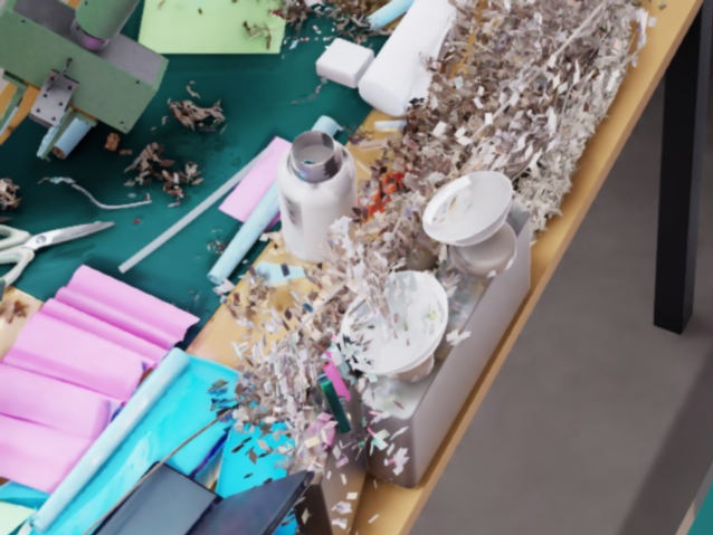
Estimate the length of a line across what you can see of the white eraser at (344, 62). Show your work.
Actual size ≈ 4.3 cm
Endpoints: (337, 82), (352, 42)
Size in the image = √((352 - 337)² + (82 - 42)²) = 43 px
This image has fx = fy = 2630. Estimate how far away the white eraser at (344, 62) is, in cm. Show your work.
Depth = focal length × actual size / size in the image = 2630 × 4.3 / 43 = 263.0 cm
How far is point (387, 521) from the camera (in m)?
2.362
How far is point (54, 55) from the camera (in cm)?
238.7
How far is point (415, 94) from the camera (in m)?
2.587
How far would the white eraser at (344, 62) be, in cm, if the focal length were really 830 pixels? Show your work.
Depth = focal length × actual size / size in the image = 830 × 4.3 / 43 = 83.0 cm
